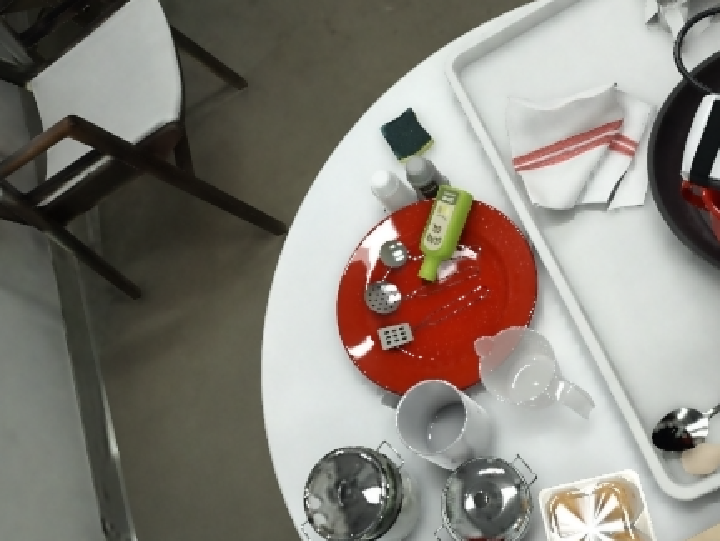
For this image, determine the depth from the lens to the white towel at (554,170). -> around 984 mm
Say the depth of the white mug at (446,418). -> around 953 mm
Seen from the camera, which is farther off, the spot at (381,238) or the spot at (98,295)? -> the spot at (98,295)
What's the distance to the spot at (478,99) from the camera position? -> around 1101 mm
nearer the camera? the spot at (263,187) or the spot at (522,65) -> the spot at (522,65)
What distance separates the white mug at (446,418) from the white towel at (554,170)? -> around 322 mm
